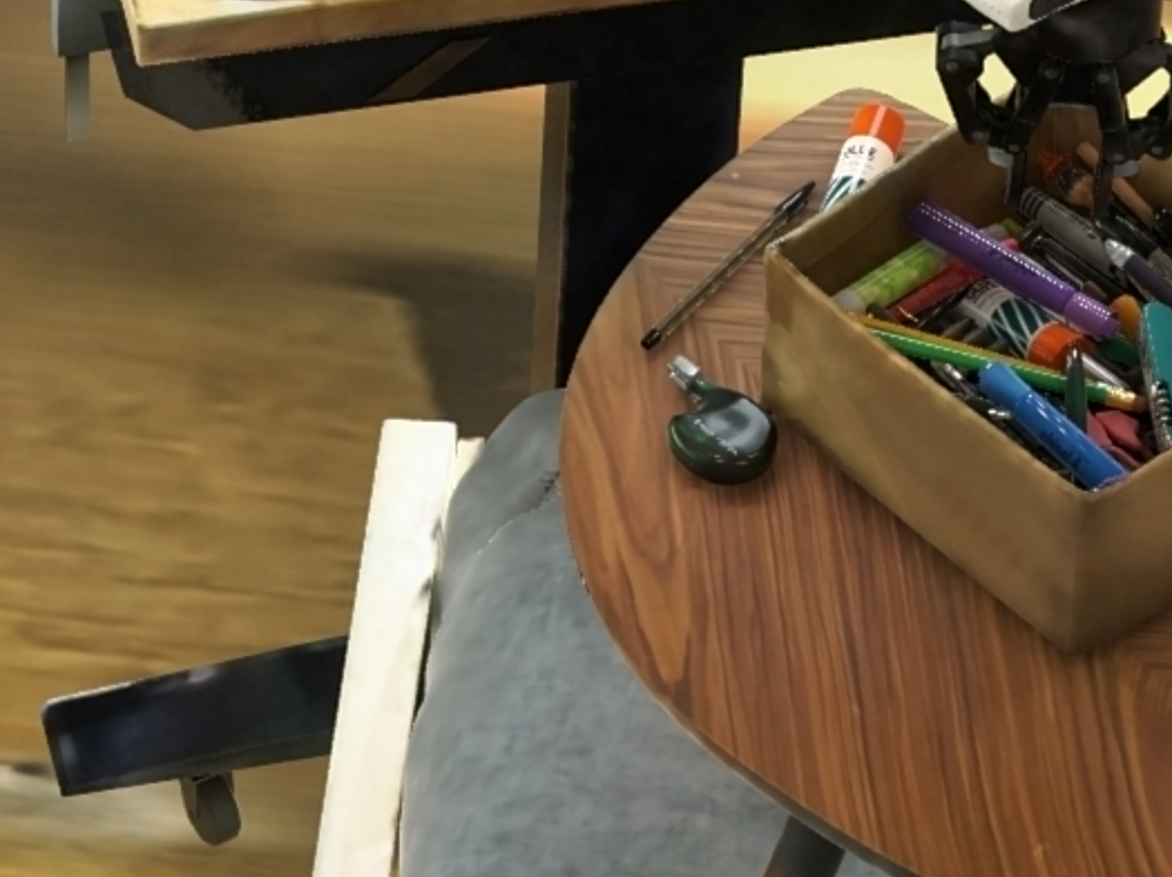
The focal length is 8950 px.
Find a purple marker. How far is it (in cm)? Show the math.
Location: (949, 226)
Endpoints: (911, 212), (1067, 301)
Apparent size = sqrt((1067 - 911)^2 + (301 - 212)^2) = 180 px
Physical size ≈ 9.3 cm
Distance from the camera = focal length * physical size / apparent size = 8950 * 9.3 / 180 = 462.4 cm
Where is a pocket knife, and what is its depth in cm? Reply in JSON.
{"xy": [1164, 387], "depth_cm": 435.9}
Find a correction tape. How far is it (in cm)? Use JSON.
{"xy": [731, 458], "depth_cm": 438.1}
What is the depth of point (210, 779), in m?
5.443
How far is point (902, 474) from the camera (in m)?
4.359
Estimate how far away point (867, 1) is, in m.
5.059
